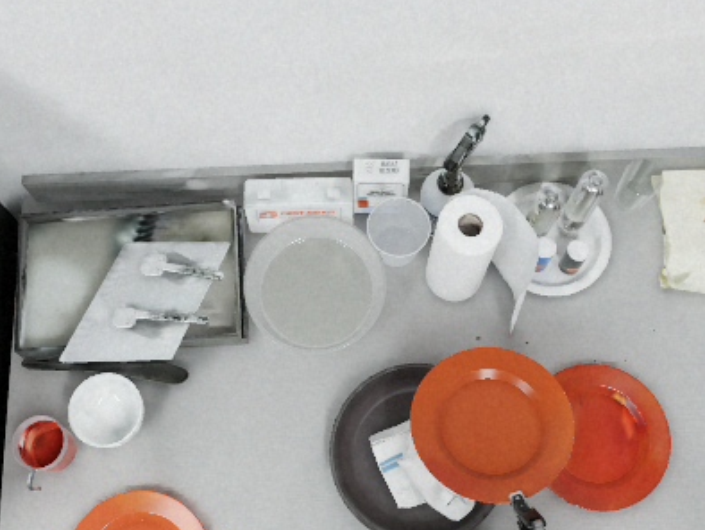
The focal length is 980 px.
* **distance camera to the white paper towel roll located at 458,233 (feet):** 5.3
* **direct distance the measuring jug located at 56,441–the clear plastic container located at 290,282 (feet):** 1.7
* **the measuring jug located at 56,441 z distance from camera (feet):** 5.9
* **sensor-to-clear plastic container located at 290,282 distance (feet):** 6.1
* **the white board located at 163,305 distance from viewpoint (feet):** 5.7
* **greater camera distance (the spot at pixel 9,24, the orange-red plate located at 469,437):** orange-red plate located at 469,437
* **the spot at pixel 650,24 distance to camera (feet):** 4.7
